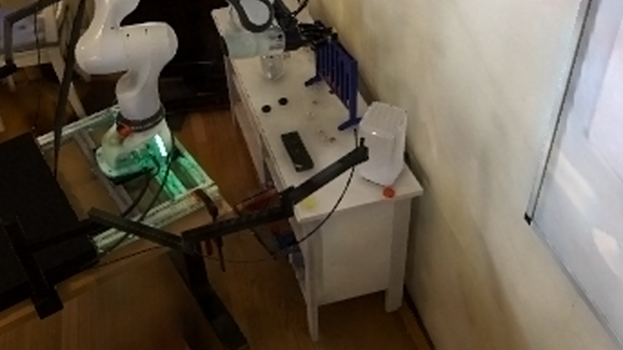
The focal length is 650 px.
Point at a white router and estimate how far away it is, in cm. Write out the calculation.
Location: (384, 138)
Edge pixels: (378, 184), (384, 103)
Size in the image = √((384 - 378)² + (184 - 103)²) = 81 px
Physical size ≈ 23.1 cm
Distance = focal length × physical size / size in the image = 650 × 23.1 / 81 = 185.4 cm
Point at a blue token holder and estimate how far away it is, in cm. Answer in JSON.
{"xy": [331, 57], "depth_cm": 204.9}
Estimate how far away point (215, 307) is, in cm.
218.7
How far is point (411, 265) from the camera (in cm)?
218.8
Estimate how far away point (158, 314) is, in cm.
233.2
